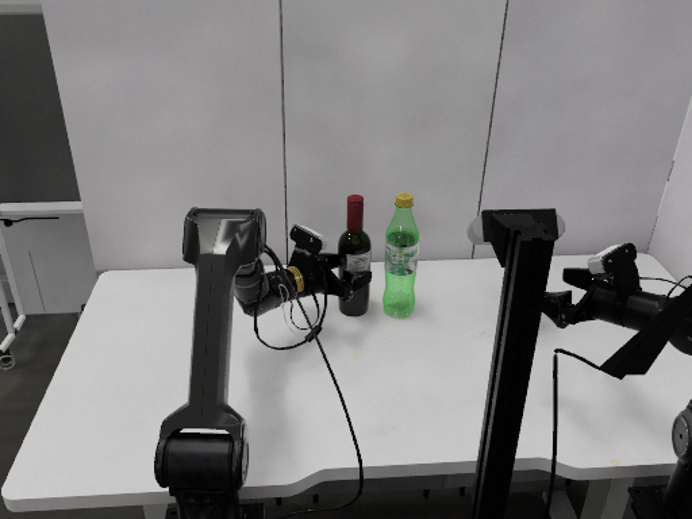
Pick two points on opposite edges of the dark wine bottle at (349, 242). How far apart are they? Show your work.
Actual span ≈ 6.1 cm
Edges: (337, 242), (371, 242)
Span in pixels = 371 - 337 = 34 px
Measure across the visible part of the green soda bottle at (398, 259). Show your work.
Actual span ≈ 6.1 cm
Edges: (384, 259), (417, 261)
Span in pixels = √((417 - 384)² + (261 - 259)²) = 33 px
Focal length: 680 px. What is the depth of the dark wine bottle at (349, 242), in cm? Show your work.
Distance from the camera = focal length × actual span / span in pixels = 680 × 6.1 / 34 = 122.0 cm
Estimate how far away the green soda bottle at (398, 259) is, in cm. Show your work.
Distance from the camera = focal length × actual span / span in pixels = 680 × 6.1 / 33 = 125.7 cm
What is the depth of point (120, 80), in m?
1.23
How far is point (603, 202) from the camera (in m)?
1.44
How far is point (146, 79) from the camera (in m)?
1.24
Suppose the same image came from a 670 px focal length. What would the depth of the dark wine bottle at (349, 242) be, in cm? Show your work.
Distance from the camera = focal length × actual span / span in pixels = 670 × 6.1 / 34 = 120.2 cm
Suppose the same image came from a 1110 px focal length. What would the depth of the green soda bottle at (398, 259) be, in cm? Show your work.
Distance from the camera = focal length × actual span / span in pixels = 1110 × 6.1 / 33 = 205.2 cm
